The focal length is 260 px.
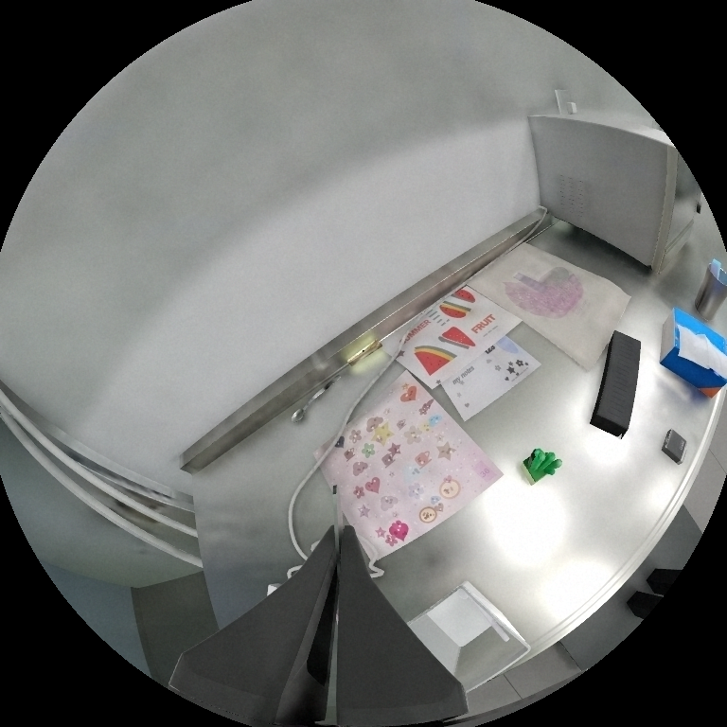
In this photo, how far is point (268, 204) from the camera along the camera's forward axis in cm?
30.7

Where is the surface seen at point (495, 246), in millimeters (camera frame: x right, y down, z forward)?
(285, -252, 477)

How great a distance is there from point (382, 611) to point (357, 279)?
17.92 inches

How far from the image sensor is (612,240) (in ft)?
1.118

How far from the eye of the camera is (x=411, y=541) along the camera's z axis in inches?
10.75

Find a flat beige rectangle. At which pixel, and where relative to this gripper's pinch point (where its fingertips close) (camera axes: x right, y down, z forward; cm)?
(532,294), offset (32.5, -19.6, 32.2)

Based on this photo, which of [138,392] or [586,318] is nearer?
[586,318]

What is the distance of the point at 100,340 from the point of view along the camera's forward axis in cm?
28.1

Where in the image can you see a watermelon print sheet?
(433, 345)

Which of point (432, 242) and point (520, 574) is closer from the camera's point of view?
point (520, 574)

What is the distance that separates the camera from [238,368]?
44.7 centimetres

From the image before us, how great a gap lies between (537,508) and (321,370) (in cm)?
41.5

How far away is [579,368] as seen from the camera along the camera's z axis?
0.984 feet

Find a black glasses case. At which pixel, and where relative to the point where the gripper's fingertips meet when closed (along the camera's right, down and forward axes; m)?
(615, 381), offset (0.345, -0.044, 0.147)

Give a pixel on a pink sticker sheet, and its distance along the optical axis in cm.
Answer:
[380, 452], 36.5 cm

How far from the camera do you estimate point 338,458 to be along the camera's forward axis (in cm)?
38.6

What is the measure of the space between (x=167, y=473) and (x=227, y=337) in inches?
18.05

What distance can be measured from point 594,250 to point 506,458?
21.06 inches

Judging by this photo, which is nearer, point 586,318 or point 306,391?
point 586,318

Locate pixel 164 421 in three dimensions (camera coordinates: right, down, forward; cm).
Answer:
(-42.0, 12.3, 43.1)

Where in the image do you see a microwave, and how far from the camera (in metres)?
(570, 158), 0.310 metres

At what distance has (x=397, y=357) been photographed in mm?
453
